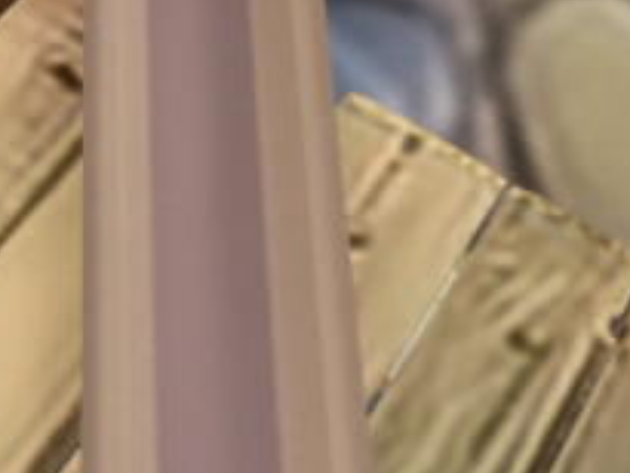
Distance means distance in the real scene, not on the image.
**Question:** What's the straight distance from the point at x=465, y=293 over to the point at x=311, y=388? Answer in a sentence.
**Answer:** They're about 0.026m apart.

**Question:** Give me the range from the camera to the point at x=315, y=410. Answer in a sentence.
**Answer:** That's 0.104m.

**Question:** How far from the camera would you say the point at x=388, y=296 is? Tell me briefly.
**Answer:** Maybe 0.119m.

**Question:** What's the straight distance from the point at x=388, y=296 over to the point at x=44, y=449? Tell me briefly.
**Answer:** roughly 0.043m

